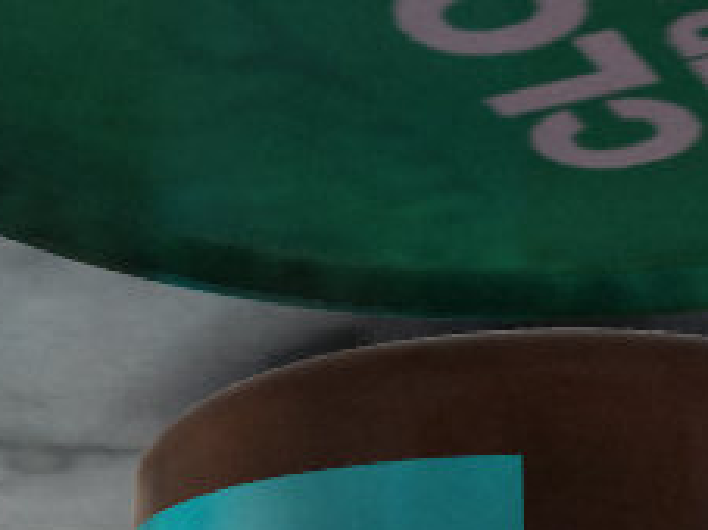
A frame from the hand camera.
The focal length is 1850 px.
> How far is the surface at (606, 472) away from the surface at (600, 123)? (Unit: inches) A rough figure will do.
2 inches
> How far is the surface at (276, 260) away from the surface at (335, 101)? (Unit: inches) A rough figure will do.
1 inch
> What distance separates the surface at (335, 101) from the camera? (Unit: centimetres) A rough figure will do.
10 centimetres
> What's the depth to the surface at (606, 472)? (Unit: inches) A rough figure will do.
6 inches
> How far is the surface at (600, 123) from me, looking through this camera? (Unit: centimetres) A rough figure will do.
10 centimetres
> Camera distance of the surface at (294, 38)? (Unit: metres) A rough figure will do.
0.10 metres
